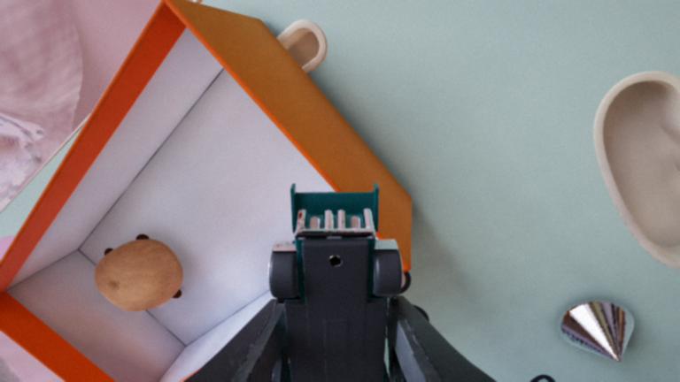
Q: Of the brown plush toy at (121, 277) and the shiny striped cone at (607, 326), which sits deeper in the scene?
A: The brown plush toy
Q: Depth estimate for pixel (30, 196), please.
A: 25.4 cm
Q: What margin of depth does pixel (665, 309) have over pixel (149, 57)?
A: 5.8 cm
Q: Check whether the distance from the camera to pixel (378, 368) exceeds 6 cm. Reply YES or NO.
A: YES
